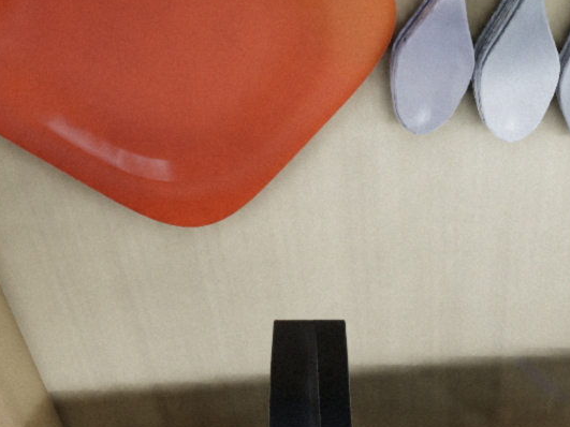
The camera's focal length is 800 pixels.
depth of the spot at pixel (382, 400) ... 0.461 m.
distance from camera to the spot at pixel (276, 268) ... 0.400 m.
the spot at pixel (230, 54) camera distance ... 0.326 m.
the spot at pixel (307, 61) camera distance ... 0.323 m.
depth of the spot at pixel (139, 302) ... 0.413 m.
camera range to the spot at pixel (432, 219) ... 0.381 m.
